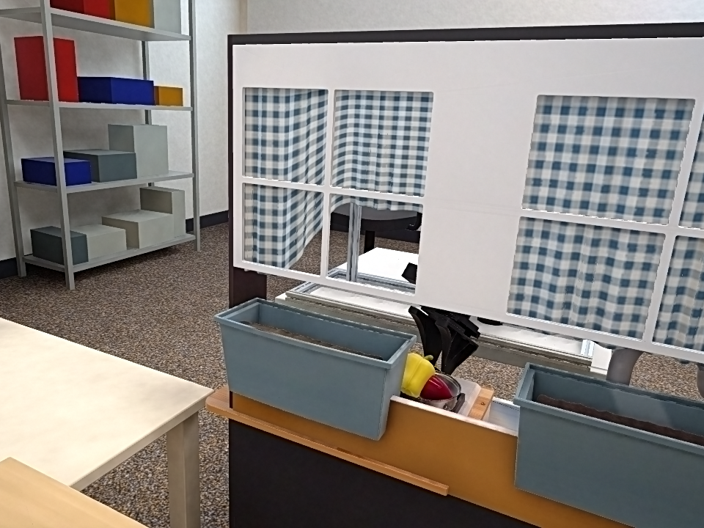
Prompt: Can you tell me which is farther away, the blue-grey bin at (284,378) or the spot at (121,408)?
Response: The spot at (121,408), by depth.

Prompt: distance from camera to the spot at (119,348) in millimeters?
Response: Roughly 2150 mm.

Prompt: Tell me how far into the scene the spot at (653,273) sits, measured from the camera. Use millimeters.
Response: About 545 mm.

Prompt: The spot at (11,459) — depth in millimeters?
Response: About 562 mm.

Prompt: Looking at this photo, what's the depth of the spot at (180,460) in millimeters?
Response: 918 mm from the camera.

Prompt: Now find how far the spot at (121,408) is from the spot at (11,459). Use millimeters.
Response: 290 mm

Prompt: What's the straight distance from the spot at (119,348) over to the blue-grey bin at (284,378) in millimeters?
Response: Estimated: 1692 mm.

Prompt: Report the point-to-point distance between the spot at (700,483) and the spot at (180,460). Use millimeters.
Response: Just about 749 mm.

